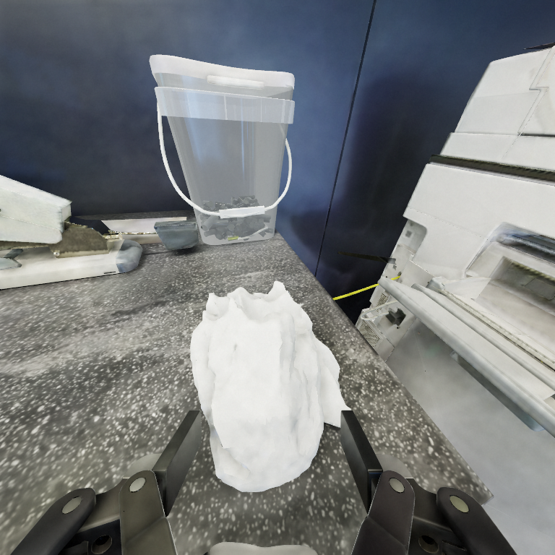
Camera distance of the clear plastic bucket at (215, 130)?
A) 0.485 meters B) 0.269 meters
B) 0.269 meters
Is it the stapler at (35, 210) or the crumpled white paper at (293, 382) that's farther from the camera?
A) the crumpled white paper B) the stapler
B) the stapler
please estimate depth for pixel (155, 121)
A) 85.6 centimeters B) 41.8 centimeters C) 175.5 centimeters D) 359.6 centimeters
B) 41.8 centimeters
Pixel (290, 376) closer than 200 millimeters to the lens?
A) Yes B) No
A) Yes
